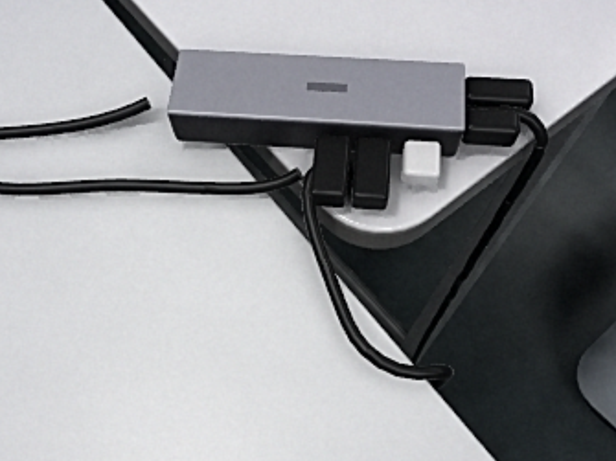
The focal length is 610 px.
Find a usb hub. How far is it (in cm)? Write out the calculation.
Position in the image: (276, 112)
Edges: (171, 123), (514, 141)
Apparent span = √((514 − 171)² + (141 − 123)²) = 343 px
Real span ≈ 13.6 cm
Distance from the camera = focal length × real span ÷ apparent span = 610 × 13.6 ÷ 343 = 24.2 cm
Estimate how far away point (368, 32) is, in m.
0.277
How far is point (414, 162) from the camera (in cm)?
23.4
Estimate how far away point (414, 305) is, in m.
1.033
